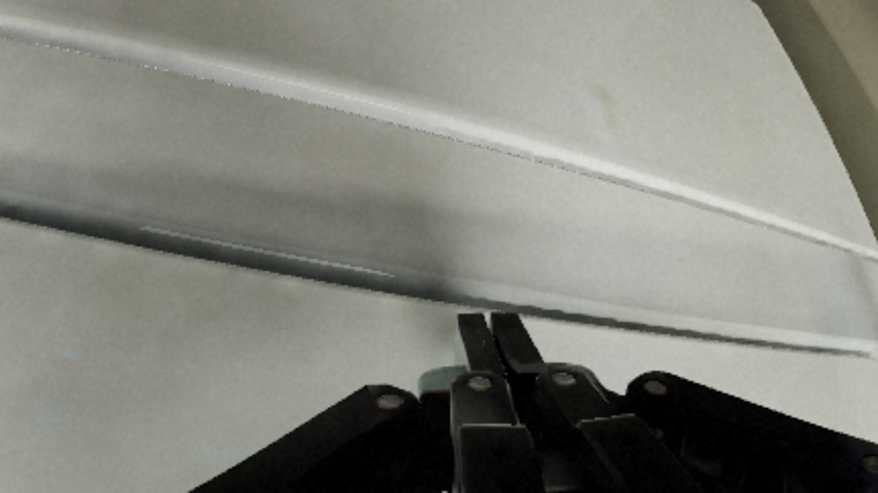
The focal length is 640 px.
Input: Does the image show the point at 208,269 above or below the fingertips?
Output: above
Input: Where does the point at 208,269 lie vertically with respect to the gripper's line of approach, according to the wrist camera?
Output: up 21 millimeters
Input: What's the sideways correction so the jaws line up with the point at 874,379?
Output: right 239 millimeters
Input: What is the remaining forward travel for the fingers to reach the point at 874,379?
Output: ~75 millimeters
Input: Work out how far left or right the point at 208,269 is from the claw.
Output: left 73 millimeters
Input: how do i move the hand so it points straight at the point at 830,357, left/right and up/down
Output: right 195 millimeters, down 56 millimeters
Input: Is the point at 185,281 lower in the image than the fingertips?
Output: no
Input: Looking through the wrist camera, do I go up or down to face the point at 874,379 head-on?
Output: down
